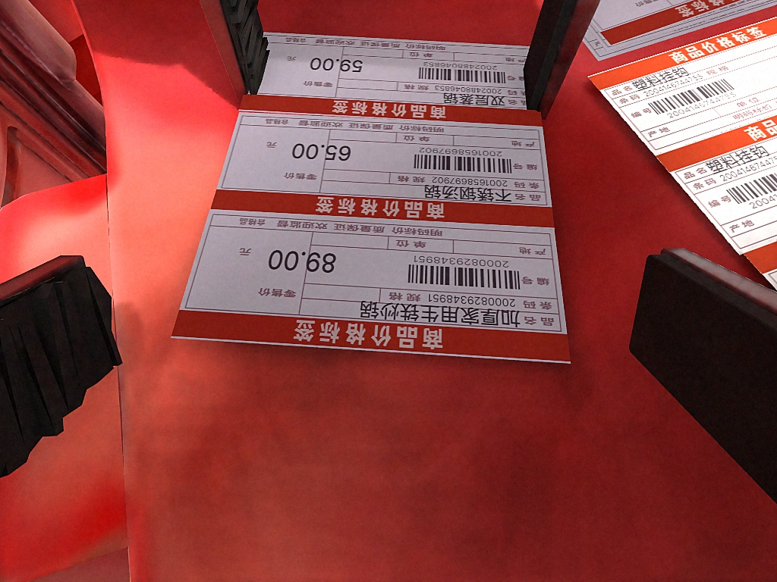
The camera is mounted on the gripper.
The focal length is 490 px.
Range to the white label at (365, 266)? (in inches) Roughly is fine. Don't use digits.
five inches

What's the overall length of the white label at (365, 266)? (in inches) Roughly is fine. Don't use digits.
four inches

